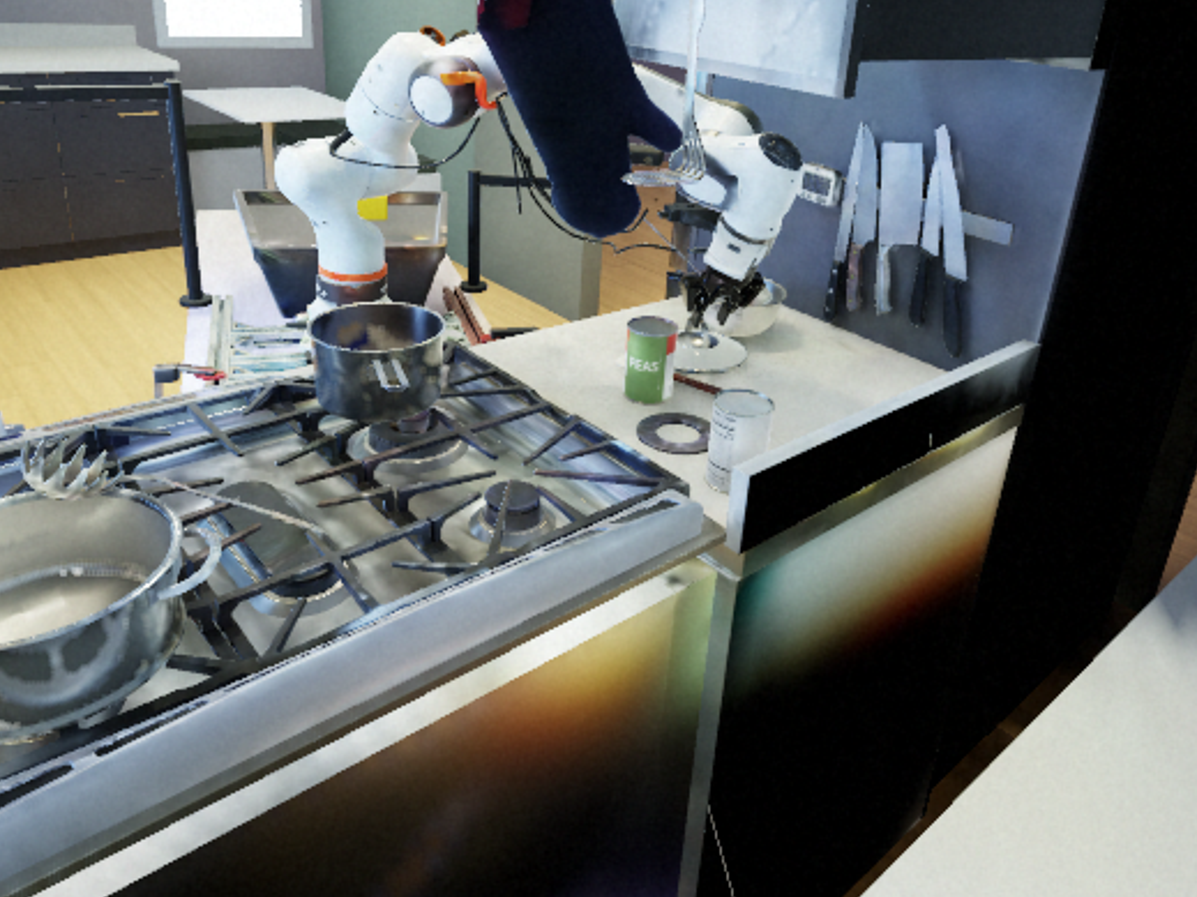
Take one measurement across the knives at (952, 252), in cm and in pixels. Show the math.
Actual span ≈ 35.8 cm
Edge pixels: (948, 136), (956, 357)
Apparent span = √((956 − 948)² + (357 − 136)²) = 221 px
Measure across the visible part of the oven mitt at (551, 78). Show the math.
Actual span ≈ 14.2 cm
Edge pixels: (510, 95), (627, 47)
Apparent span = √((627 − 510)² + (95 − 47)²) = 126 px
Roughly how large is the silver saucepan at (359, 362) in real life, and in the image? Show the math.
Actual span ≈ 15.4 cm
Edge pixels: (313, 362), (442, 362)
Apparent span = 442 − 313 = 129 px
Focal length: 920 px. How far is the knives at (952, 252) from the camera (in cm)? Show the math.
Depth = focal length × actual span ÷ apparent span = 920 × 35.8 ÷ 221 = 149.0 cm
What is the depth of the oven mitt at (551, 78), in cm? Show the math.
Depth = focal length × actual span ÷ apparent span = 920 × 14.2 ÷ 126 = 103.7 cm
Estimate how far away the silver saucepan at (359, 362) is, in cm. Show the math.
Depth = focal length × actual span ÷ apparent span = 920 × 15.4 ÷ 129 = 109.8 cm
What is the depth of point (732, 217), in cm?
131.4
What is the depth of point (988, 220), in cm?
144.6
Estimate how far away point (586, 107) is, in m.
1.050
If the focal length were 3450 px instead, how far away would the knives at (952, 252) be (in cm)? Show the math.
Depth = focal length × actual span ÷ apparent span = 3450 × 35.8 ÷ 221 = 558.9 cm
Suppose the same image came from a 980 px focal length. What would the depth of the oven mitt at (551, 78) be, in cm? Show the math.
Depth = focal length × actual span ÷ apparent span = 980 × 14.2 ÷ 126 = 110.4 cm
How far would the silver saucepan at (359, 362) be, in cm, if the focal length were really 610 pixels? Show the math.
Depth = focal length × actual span ÷ apparent span = 610 × 15.4 ÷ 129 = 72.8 cm
